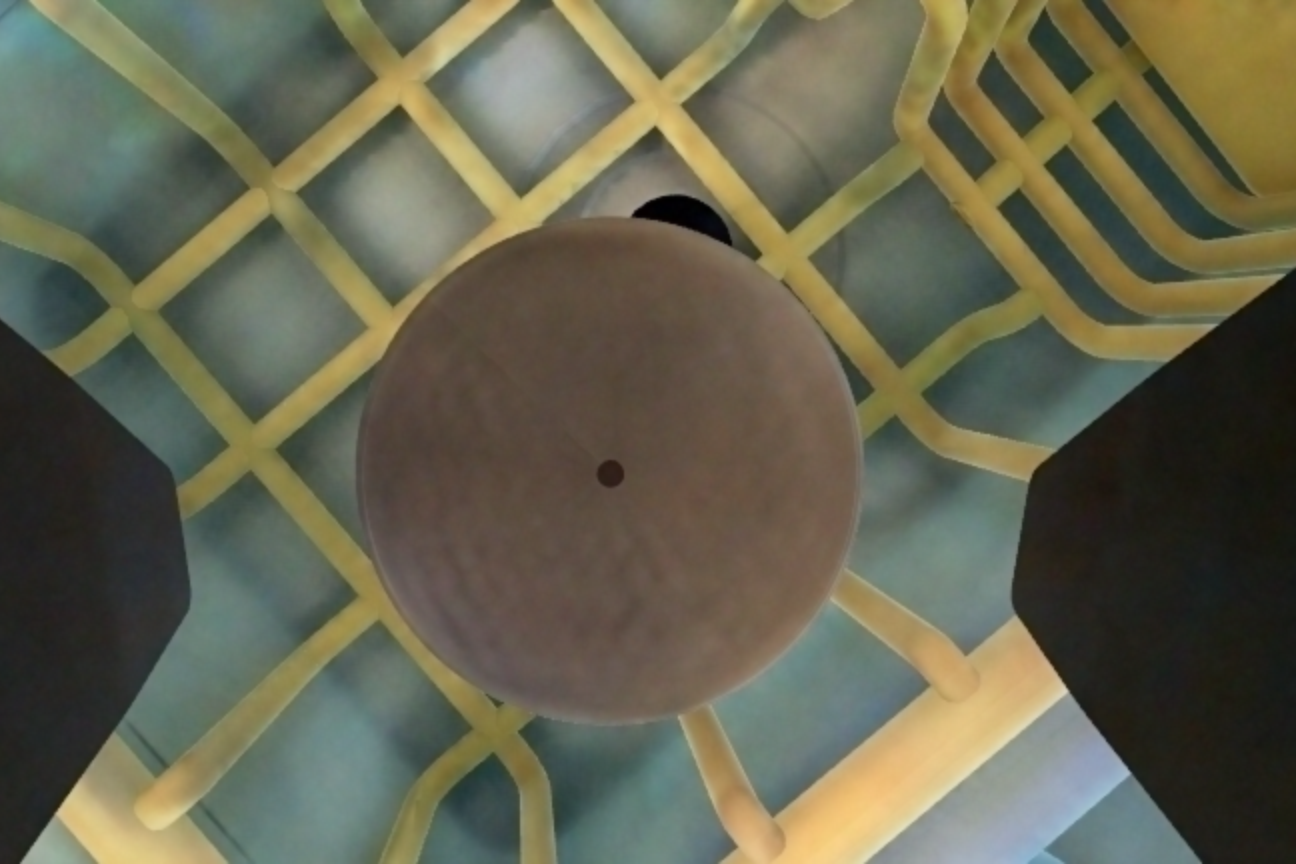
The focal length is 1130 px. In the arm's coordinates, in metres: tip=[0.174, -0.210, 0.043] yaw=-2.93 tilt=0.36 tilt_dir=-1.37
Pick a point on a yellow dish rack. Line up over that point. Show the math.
Yellow dish rack: pixel (1239, 51)
Going straight down, the gripper lands at: (596, 510)
Error right in the image ≈ 0.077 m
Error up in the image ≈ 0.052 m
Image right, in the arm's axes = (cos(yaw), sin(yaw)) = (cos(-2.93), sin(-2.93)) = (-0.978, -0.210)
Image up, in the arm's axes = (-sin(yaw), cos(yaw)) = (0.210, -0.978)
Move = error right * image right + error up * image up = 0.077 * (-0.978, -0.210) + 0.052 * (0.210, -0.978) = (-0.064, -0.067) m
Target = tip + move = (0.174, -0.210) + (-0.064, -0.067) = (0.110, -0.277) m
Length of the move = sqrt((-0.064)^2 + (-0.067)^2) = 0.093 m
Already lined up (within 0.02 m)? 0.093 >= 0.02, so no
